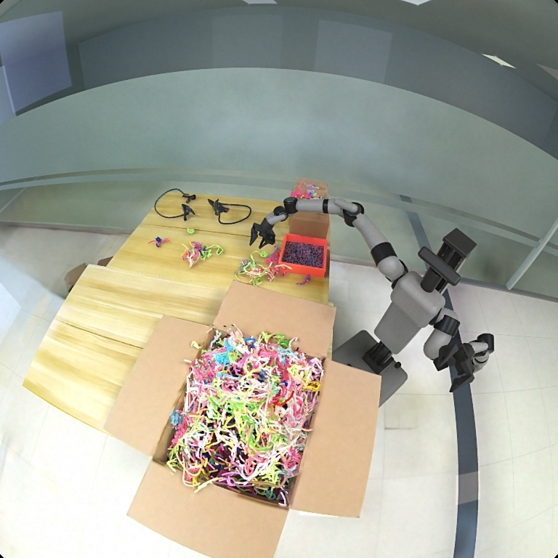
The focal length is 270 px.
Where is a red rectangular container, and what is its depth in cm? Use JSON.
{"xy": [313, 273], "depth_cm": 132.1}
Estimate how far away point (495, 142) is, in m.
1.347
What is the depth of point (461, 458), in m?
1.286
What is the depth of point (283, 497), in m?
0.590
